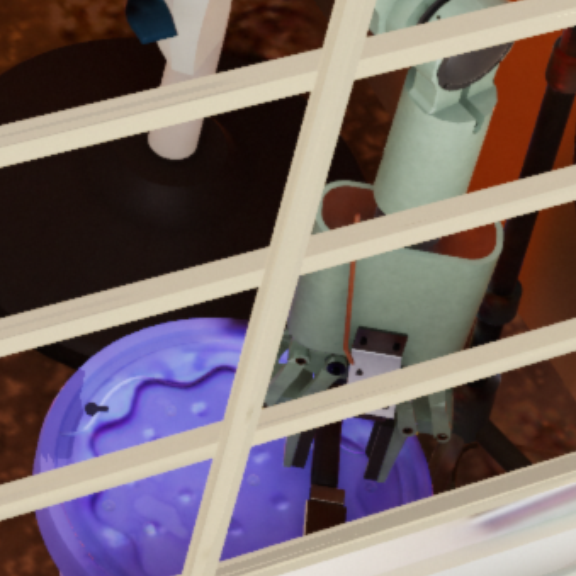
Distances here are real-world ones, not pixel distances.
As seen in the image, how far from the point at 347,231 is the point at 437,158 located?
414 millimetres

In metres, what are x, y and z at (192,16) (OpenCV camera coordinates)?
(-0.059, -0.170, 1.968)

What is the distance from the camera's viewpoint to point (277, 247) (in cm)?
113.4

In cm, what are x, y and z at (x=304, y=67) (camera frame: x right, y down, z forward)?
(0.6, -7.5, 106.9)

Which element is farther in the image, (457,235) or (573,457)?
(457,235)

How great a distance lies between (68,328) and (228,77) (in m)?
0.119

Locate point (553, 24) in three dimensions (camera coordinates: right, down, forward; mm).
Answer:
(93, -93, 1113)

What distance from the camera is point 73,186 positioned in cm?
215.6

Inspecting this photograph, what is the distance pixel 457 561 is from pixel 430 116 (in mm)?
226

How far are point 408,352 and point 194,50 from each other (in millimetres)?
382

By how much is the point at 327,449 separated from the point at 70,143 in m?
0.793

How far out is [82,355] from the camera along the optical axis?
210.6cm

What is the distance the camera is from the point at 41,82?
7.333 feet

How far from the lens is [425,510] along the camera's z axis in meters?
1.357

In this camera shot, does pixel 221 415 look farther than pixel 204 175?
No

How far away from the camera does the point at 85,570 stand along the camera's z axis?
1.747 m

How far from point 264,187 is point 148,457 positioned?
0.981 metres

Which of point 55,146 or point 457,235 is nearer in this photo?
point 55,146

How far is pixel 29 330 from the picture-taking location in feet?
3.644

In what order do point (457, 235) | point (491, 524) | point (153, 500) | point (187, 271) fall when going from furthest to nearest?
point (153, 500), point (457, 235), point (491, 524), point (187, 271)

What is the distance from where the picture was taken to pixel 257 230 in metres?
2.165

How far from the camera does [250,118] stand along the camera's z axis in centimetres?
223.5

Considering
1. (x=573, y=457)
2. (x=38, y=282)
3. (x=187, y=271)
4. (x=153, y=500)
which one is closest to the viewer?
(x=187, y=271)
